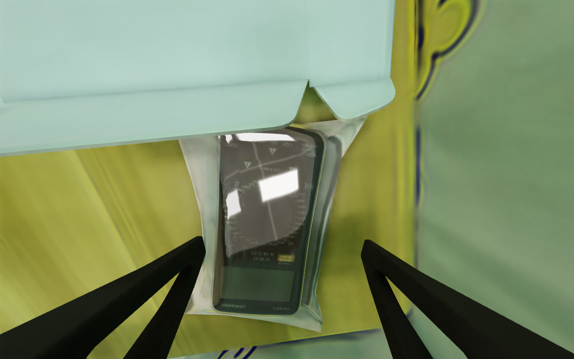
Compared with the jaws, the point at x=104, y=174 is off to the left.
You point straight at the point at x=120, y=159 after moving 5 inches left and 1 inch up.
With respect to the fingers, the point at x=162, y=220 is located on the left.
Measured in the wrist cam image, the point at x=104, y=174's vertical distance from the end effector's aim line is 1 inch up.
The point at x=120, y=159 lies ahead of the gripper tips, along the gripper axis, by 2 inches.
